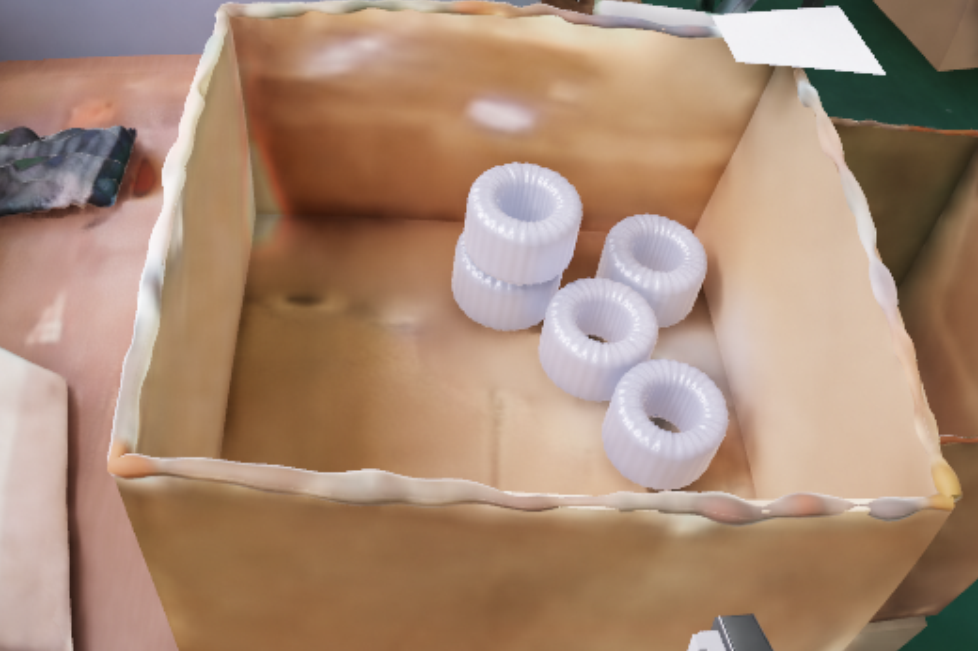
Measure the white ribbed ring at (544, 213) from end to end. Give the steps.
Real span ≈ 6.3 cm
Edge pixels: (466, 211), (577, 237)
Apparent span = √((577 − 466)² + (237 − 211)²) = 114 px
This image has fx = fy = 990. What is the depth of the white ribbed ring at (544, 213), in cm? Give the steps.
Depth = focal length × real span ÷ apparent span = 990 × 6.3 ÷ 114 = 54.7 cm
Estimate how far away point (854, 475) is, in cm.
40.0
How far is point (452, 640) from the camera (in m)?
0.397
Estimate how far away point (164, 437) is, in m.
0.392
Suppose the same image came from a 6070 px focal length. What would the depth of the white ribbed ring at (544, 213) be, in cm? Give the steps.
Depth = focal length × real span ÷ apparent span = 6070 × 6.3 ÷ 114 = 335.4 cm
